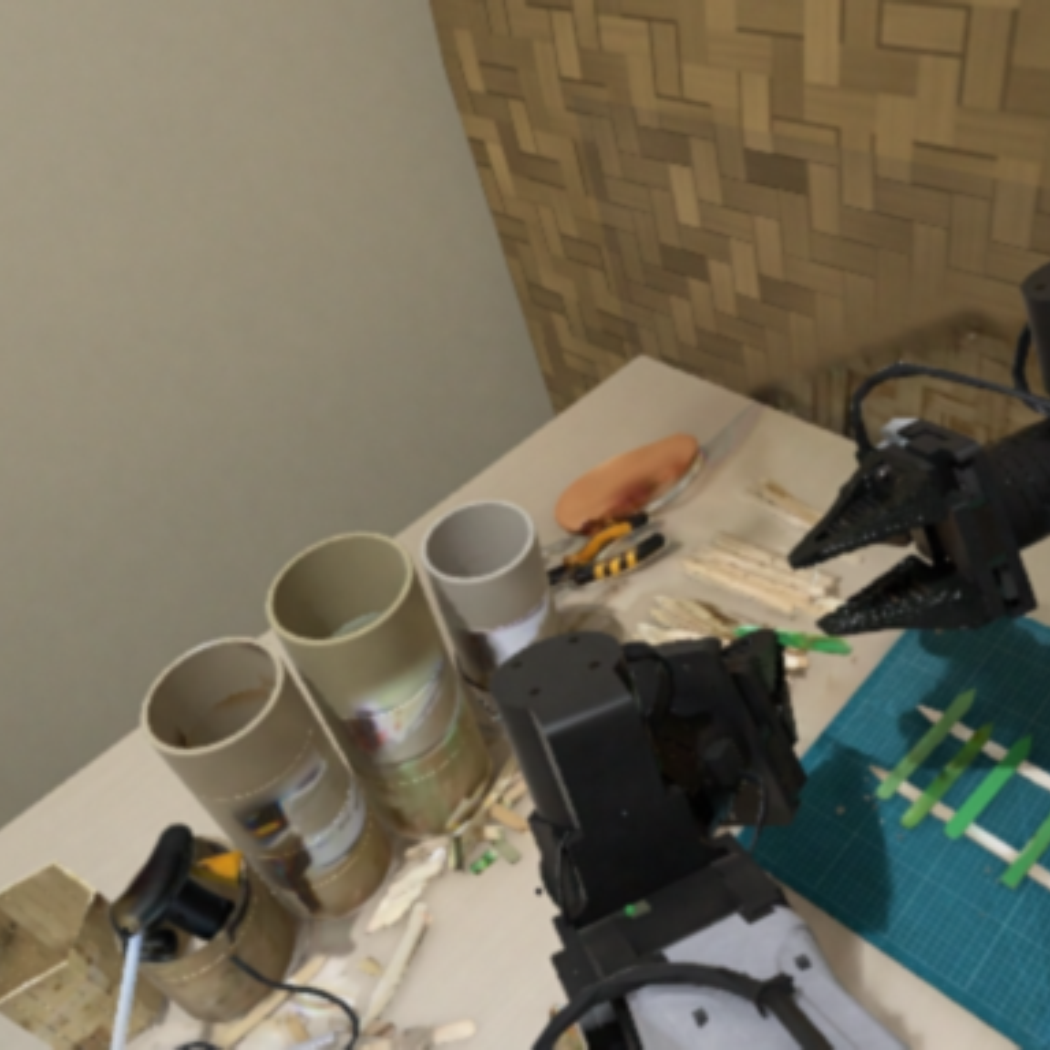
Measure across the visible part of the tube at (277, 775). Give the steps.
Physical span ≈ 8.3 cm
Endpoints: (217, 825), (327, 735)
Apparent span = √((327 - 217)² + (825 - 735)²) = 142 px
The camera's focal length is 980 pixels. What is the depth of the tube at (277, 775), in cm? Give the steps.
Depth = focal length · physical span / apparent span = 980 · 8.3 / 142 = 57.3 cm
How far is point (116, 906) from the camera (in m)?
0.596
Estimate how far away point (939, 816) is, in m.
0.653
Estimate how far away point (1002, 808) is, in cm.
65.1
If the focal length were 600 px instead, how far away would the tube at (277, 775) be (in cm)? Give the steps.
Depth = focal length · physical span / apparent span = 600 · 8.3 / 142 = 35.1 cm
